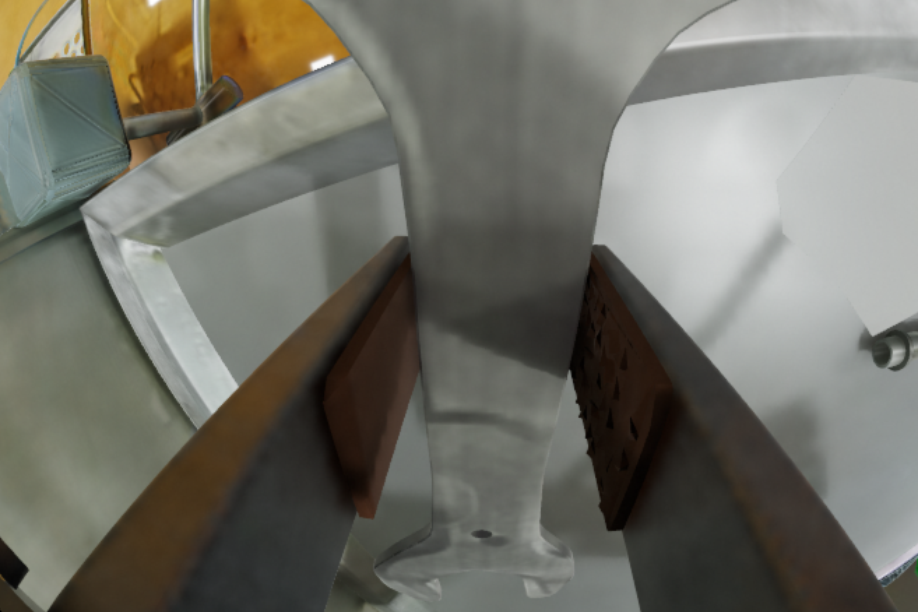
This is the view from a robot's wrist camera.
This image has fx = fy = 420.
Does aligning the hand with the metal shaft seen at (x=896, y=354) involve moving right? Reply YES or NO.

YES

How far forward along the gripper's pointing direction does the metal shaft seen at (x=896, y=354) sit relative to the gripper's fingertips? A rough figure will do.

Approx. 3in

